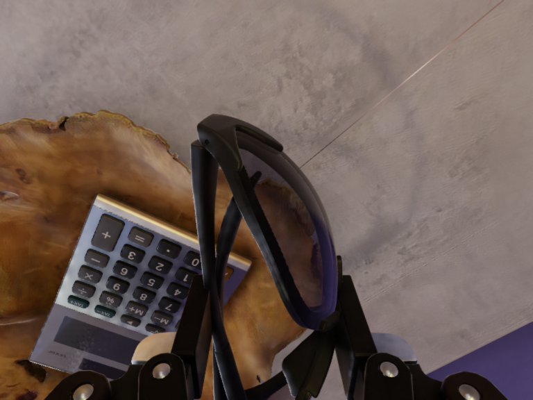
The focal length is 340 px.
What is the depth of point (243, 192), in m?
0.085
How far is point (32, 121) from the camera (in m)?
0.147
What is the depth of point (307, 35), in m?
0.180
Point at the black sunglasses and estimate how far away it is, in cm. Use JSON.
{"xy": [257, 181], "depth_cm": 8.9}
